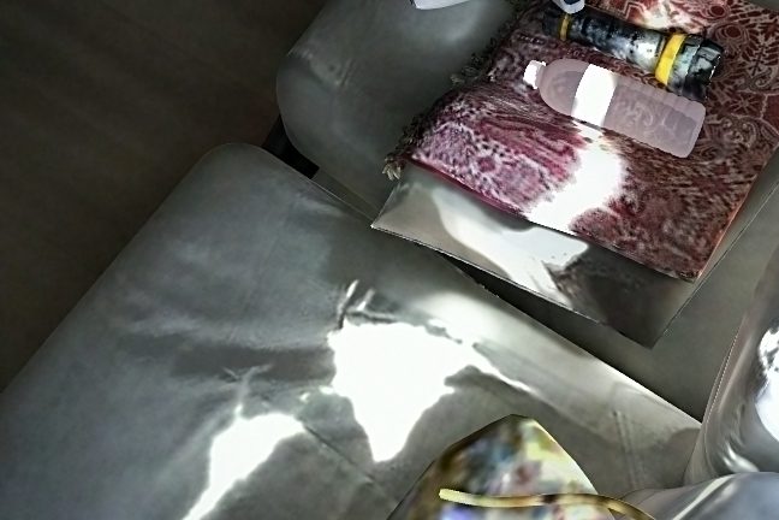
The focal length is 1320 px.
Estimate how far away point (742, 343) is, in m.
1.20
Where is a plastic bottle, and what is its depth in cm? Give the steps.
Pixel: (587, 83)
Opposite edges: (537, 74), (699, 133)
Span in the image = sqrt((699 - 537)^2 + (133 - 74)^2) = 172 px
Physical span: about 18.7 cm
Distance = focal length * physical span / span in the image = 1320 * 18.7 / 172 = 143.5 cm
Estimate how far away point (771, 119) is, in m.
1.42
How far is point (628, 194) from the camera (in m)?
1.34
